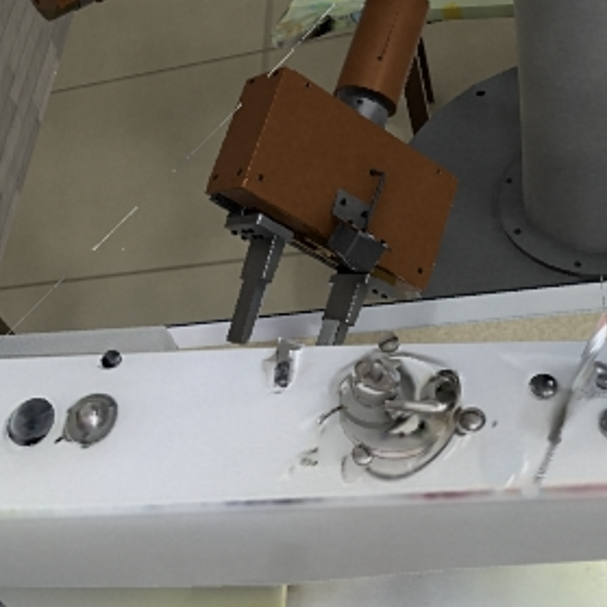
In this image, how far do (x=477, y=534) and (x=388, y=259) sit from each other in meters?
0.215

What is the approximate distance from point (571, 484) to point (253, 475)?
129mm

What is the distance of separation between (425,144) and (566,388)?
98.2 cm

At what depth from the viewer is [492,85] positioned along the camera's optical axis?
1.377m

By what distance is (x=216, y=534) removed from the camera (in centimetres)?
43.3

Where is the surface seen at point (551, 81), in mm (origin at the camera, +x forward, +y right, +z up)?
(974, 257, 234)

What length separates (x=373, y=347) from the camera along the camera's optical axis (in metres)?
0.442

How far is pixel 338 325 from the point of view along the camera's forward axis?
1.914 feet

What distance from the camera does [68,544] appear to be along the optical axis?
0.455 metres

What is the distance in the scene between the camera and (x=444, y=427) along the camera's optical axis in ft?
1.317

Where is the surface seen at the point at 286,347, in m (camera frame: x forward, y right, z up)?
(0.439, -0.009, -0.020)

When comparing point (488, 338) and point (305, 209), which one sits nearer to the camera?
point (305, 209)

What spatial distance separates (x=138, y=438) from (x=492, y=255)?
0.849 metres

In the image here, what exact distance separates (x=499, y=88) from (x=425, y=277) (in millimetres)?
848

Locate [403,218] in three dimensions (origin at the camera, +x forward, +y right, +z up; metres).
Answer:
(0.596, 0.063, 0.055)

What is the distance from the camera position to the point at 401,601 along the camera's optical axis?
588 mm

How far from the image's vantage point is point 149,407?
44.0cm

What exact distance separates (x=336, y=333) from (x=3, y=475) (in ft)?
0.755

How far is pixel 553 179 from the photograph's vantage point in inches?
43.17
